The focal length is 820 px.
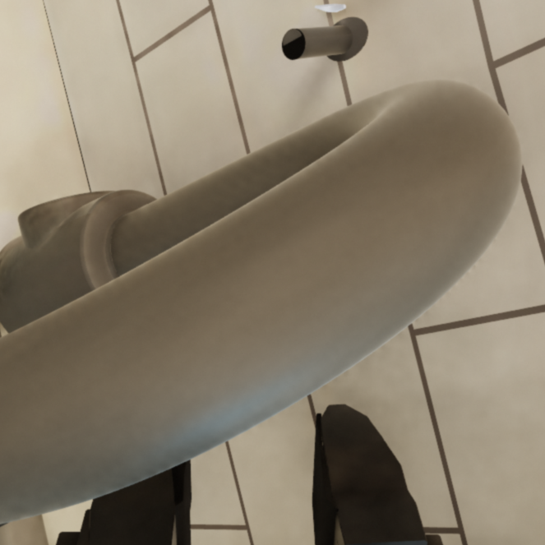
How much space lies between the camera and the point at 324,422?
0.559ft

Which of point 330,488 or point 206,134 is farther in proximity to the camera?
point 206,134

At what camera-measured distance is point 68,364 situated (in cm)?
8.9

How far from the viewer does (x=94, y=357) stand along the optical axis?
8.8 centimetres

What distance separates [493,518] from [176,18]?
161mm

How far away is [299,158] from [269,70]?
0.210ft

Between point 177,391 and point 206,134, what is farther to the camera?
point 206,134

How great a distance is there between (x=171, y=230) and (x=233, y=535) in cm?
11.1

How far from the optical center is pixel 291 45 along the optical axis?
18.9cm

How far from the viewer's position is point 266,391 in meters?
0.090

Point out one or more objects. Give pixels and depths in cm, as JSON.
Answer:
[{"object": "tap spout", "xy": [154, 381], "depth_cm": 8.7}]

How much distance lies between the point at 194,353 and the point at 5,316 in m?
0.164

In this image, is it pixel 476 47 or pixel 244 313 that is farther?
pixel 476 47

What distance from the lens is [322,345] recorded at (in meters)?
0.090

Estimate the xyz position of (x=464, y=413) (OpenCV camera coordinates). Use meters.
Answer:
(0.045, 0.033, 0.195)

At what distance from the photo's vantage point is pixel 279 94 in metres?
0.219

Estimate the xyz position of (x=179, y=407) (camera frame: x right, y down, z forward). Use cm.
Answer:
(-1.0, 1.5, 8.8)

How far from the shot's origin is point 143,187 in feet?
0.852
